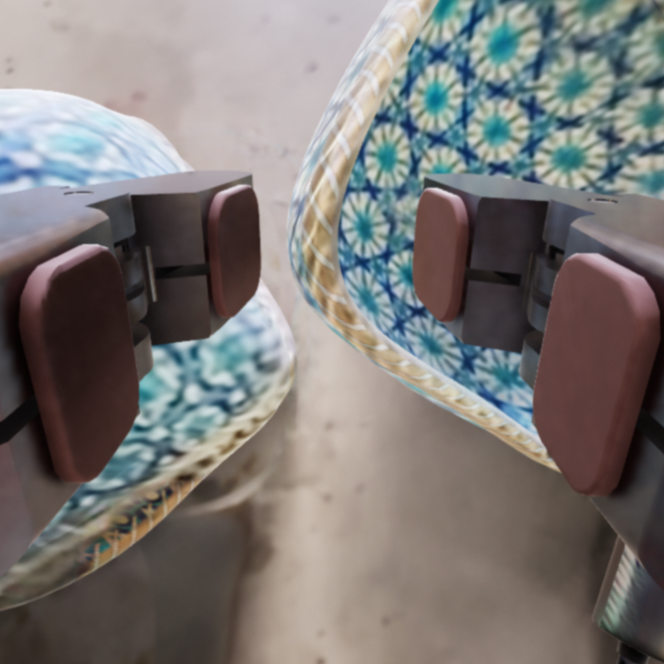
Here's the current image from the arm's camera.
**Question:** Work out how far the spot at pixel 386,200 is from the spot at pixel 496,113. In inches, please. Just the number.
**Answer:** 3.3

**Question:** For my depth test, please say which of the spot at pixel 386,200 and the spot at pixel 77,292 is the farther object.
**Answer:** spot at pixel 386,200

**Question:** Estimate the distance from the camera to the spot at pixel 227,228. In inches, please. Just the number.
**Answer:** 4.5

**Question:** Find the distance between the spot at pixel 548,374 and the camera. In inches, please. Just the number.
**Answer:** 2.9

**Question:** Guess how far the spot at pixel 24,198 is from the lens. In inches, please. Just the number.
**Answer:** 3.3

